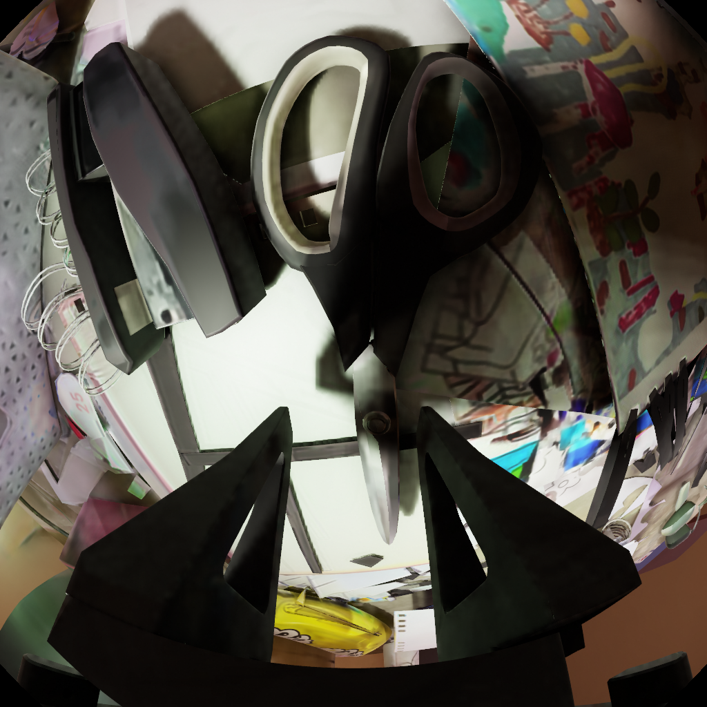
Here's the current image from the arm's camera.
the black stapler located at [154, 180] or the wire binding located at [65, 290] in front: The black stapler.
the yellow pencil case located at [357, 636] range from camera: 22 cm.
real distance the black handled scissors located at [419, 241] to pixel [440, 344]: 4 cm.
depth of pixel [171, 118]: 6 cm.
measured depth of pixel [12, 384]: 10 cm.
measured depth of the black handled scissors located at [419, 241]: 8 cm.
